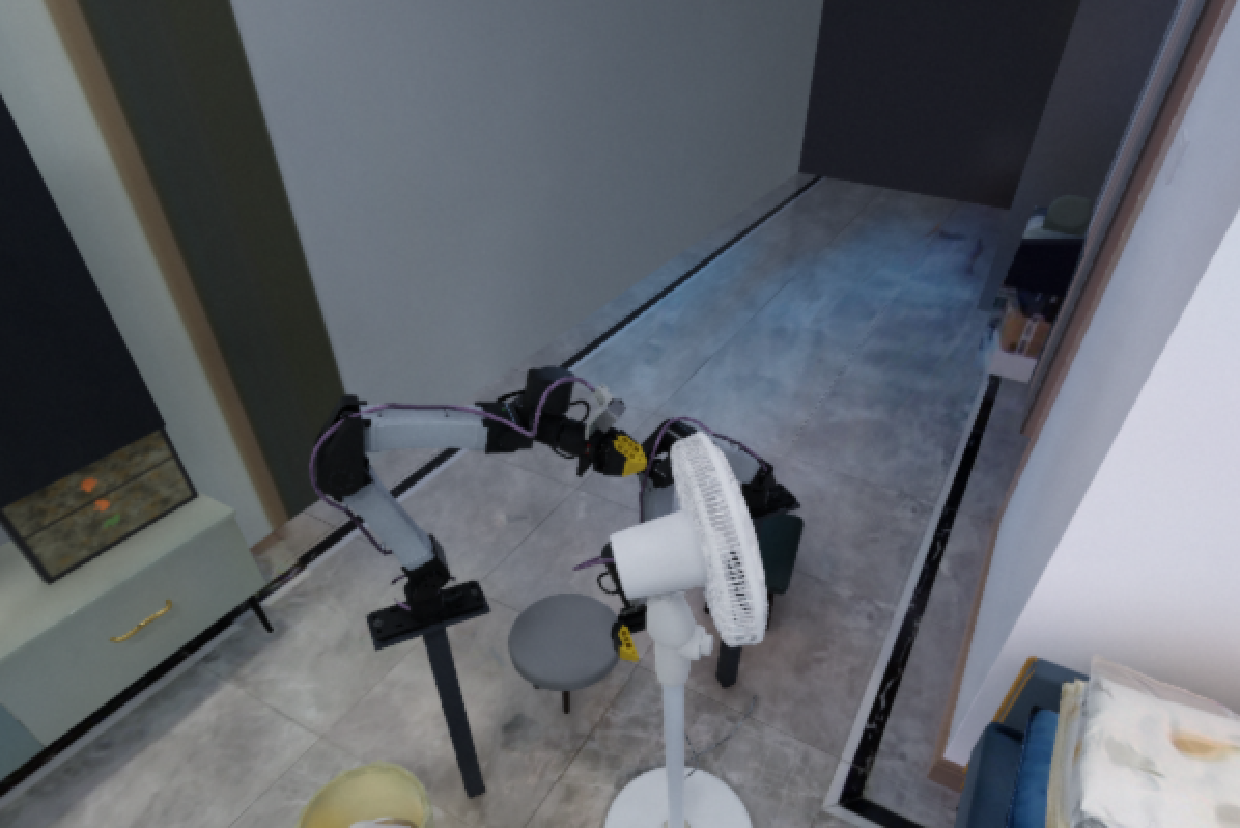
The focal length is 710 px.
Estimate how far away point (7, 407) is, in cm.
139.1
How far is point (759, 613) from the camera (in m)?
0.955
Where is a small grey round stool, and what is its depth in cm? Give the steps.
Location: (556, 625)
Edge pixels: (527, 680), (604, 604)
Size in pixels = √((604 - 527)² + (680 - 604)²) = 108 px
Physical size ≈ 27.6 cm
Depth = focal length · physical size / size in pixels = 710 · 27.6 / 108 = 181.4 cm
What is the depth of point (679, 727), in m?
1.349
